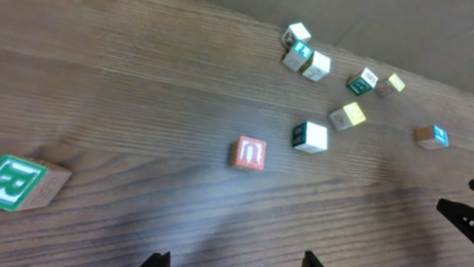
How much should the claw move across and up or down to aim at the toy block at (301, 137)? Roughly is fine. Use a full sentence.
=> Lining the jaws up with the toy block at (301, 137) requires a translation of 0.08 metres right and 0.02 metres up.
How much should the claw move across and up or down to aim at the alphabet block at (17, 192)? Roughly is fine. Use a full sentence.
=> Lining the jaws up with the alphabet block at (17, 192) requires a translation of 0.15 metres left and 0.01 metres up.
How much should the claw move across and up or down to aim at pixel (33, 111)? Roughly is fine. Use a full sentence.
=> Lining the jaws up with pixel (33, 111) requires a translation of 0.19 metres left and 0.06 metres up.
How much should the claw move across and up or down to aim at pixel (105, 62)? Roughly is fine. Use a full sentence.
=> Lining the jaws up with pixel (105, 62) requires a translation of 0.15 metres left and 0.11 metres up.
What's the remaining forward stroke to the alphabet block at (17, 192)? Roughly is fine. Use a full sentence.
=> Ignoring sideways offset, the alphabet block at (17, 192) is ahead of the fingertips along the tool axis by 0.03 metres.
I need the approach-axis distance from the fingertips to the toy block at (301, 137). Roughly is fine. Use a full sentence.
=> Looking down the gripper's axis, the fingertips are behind the toy block at (301, 137) by 0.13 metres.
